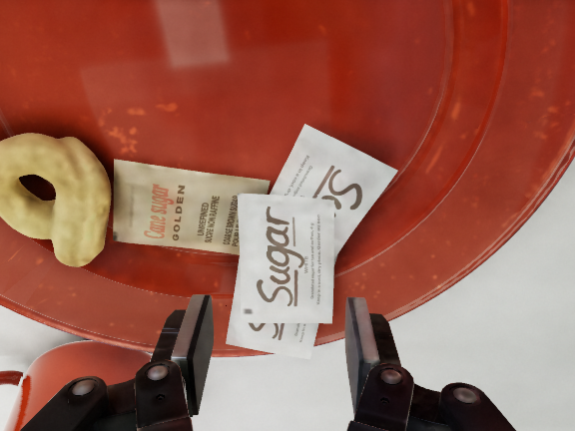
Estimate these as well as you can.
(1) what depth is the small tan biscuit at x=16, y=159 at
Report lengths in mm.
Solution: 172 millimeters.
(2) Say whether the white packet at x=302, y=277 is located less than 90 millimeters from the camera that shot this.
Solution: Nope.
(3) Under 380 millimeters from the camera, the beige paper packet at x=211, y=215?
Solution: Yep.
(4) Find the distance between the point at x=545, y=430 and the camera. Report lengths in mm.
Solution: 354 millimeters.
